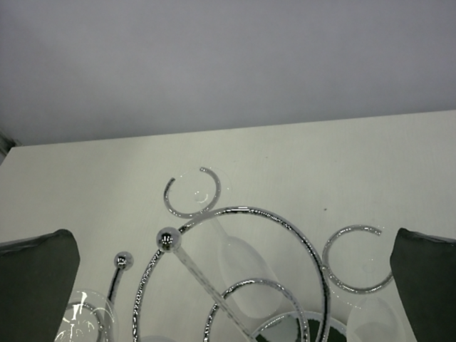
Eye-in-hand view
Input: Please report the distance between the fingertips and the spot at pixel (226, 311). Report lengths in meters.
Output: 0.213 meters
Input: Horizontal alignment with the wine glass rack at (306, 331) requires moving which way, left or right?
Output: right
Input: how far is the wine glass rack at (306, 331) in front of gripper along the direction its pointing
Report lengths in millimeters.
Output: 92 millimeters
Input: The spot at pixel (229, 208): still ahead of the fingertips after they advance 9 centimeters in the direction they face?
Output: yep
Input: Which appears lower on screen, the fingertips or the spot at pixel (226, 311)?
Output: the spot at pixel (226, 311)
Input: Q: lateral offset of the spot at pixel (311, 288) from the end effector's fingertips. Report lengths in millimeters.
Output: 98 millimeters right
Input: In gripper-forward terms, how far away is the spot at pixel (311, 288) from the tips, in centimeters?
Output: 23.7 centimeters
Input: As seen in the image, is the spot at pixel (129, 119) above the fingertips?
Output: yep
